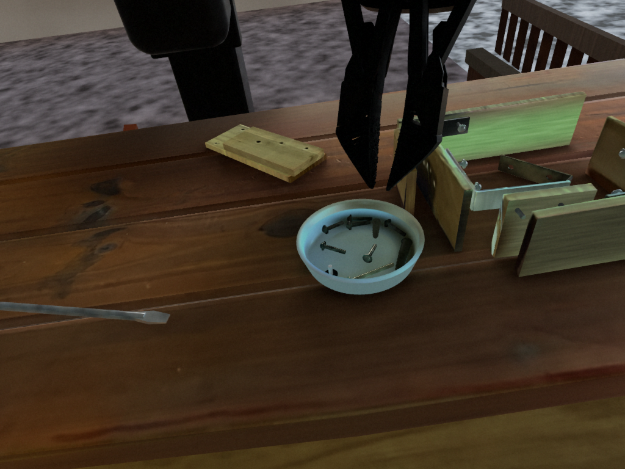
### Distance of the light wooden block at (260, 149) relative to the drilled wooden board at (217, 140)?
Roughly 8.2 cm.

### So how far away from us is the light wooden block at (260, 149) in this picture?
46.5 cm from the camera.

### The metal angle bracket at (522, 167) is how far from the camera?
Its depth is about 38.8 cm.

